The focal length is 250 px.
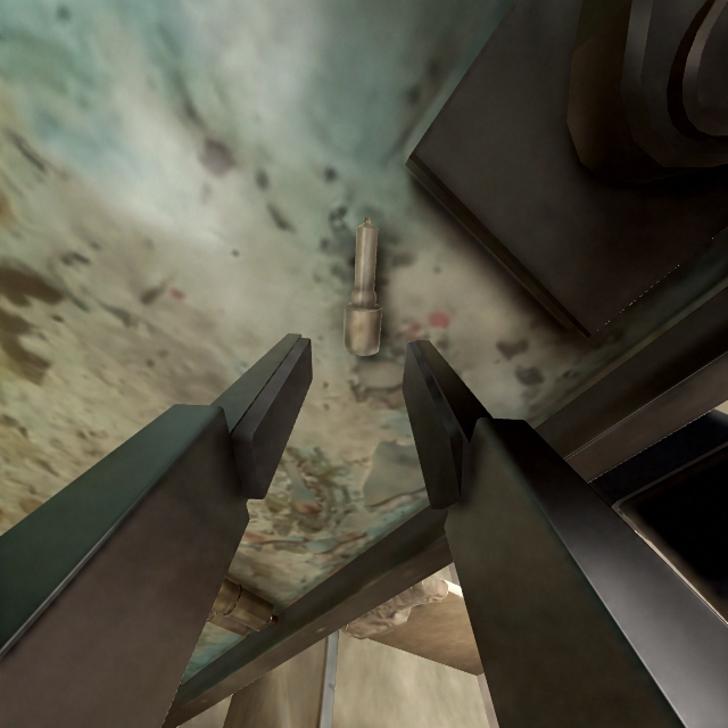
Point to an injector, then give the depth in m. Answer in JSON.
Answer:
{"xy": [237, 602], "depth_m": 0.178}

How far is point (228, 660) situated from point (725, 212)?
432 mm

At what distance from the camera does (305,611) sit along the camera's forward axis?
0.183 meters

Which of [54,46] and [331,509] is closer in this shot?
[54,46]

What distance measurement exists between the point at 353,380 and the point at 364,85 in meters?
0.097

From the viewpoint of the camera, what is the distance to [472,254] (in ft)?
0.294

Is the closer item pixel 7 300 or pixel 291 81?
pixel 291 81

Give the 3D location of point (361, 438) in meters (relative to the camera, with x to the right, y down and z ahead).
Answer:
(-0.001, 0.038, 0.127)

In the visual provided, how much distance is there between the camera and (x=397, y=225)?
0.281 feet

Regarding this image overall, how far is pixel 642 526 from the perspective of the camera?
275 millimetres

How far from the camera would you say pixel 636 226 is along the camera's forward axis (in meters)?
0.076

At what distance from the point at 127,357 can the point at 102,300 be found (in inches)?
0.97

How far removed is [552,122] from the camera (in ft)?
0.216

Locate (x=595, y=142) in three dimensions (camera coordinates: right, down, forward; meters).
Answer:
(0.058, -0.055, 0.062)

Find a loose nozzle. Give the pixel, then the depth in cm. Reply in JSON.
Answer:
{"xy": [365, 327], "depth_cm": 8.7}

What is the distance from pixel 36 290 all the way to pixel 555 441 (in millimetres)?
223

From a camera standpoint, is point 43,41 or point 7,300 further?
point 7,300

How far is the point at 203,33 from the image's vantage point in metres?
0.067

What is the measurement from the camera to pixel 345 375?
11.2cm
